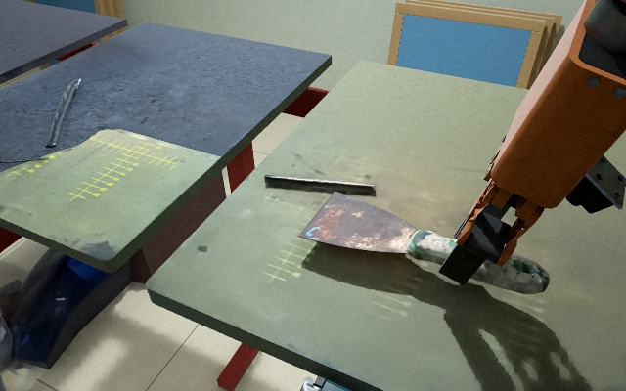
Ranking the spot at (442, 170) and the rusty scraper at (342, 213) by depth, the farther comes out as the spot at (442, 170).
From where the picture was taken, the thin metal strip at (285, 180) is about 20 in away.
A straight line from the thin metal strip at (285, 180) to the spot at (442, 170) would be 7 in long.
The additional distance from the camera to the spot at (326, 152), beyond the spot at (276, 269), is 5 in.
In the depth comparison of the spot at (592, 41) and the spot at (125, 194), the closer one is the spot at (592, 41).
Measured from the camera, the farther of the spot at (309, 89) and the spot at (336, 368) is the spot at (309, 89).
